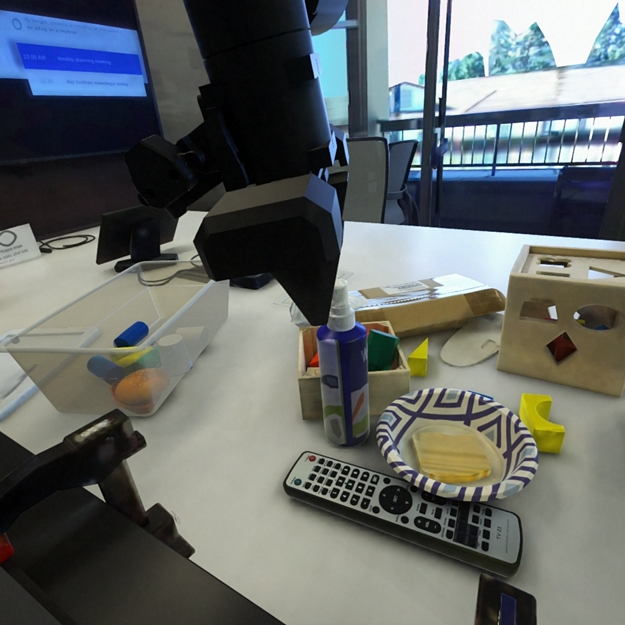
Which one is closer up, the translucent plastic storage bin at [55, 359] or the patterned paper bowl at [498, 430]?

The patterned paper bowl

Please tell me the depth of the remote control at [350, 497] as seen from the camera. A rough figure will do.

0.35 m

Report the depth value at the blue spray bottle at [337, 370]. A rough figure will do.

0.39 m

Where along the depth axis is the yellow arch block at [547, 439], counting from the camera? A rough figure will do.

0.40 m

